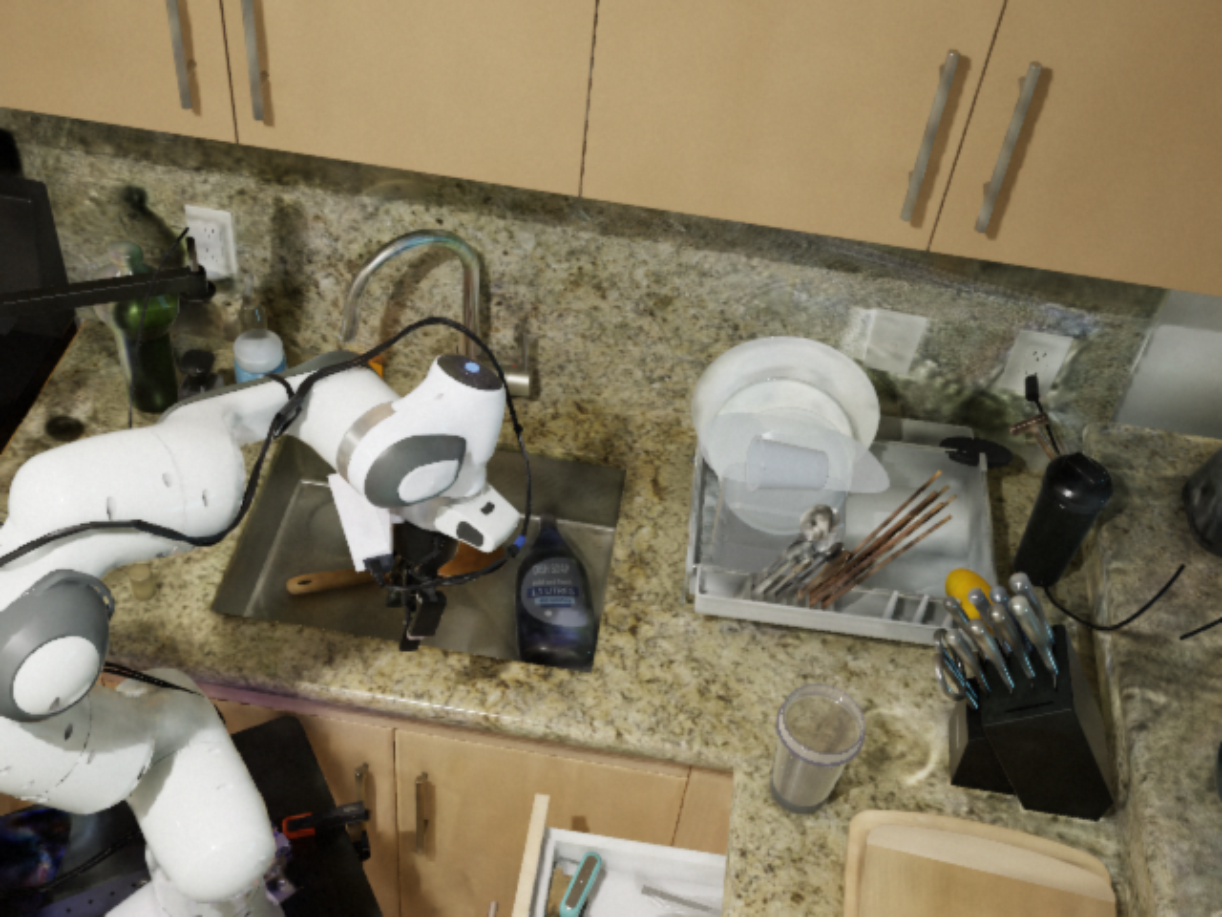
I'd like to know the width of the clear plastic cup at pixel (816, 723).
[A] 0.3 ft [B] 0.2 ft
A
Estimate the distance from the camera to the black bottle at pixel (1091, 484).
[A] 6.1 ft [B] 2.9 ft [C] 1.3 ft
A
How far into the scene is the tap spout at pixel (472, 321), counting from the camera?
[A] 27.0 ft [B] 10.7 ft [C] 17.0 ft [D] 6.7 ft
D
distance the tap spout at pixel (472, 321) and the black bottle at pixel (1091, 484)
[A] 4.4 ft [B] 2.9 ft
B
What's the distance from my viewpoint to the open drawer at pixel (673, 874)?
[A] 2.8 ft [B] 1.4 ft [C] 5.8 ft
C
